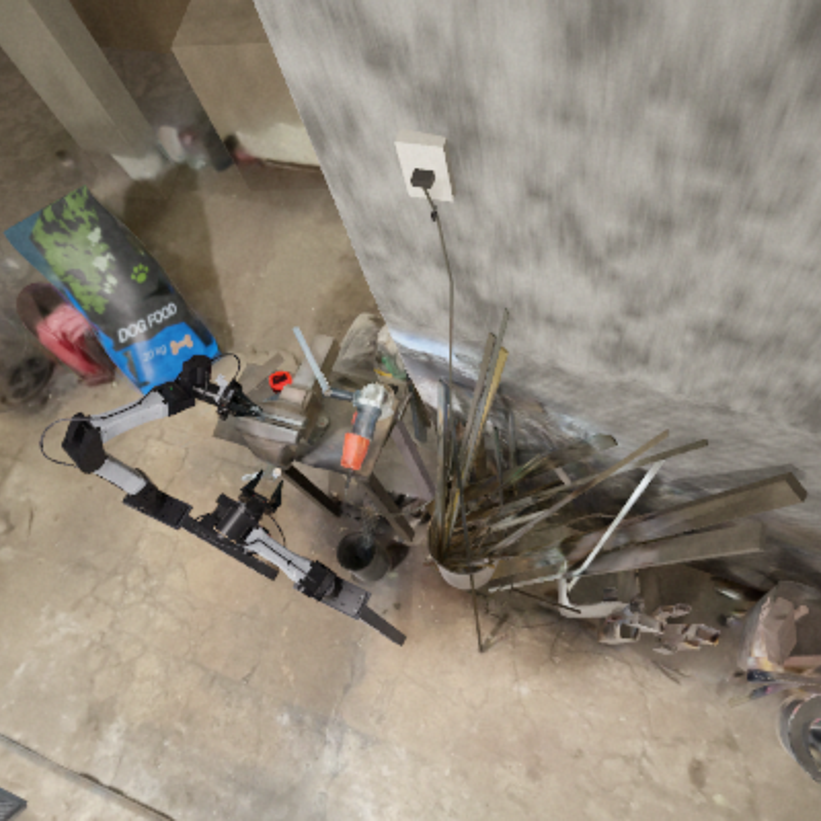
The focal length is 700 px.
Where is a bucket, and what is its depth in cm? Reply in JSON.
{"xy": [785, 723], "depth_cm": 232.6}
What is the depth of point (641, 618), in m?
2.355
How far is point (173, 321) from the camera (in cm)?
316.0
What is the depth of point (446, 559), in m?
2.636
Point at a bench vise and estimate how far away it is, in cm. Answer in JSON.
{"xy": [304, 403], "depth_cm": 206.1}
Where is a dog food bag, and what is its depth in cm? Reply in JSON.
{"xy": [165, 323], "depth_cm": 313.7}
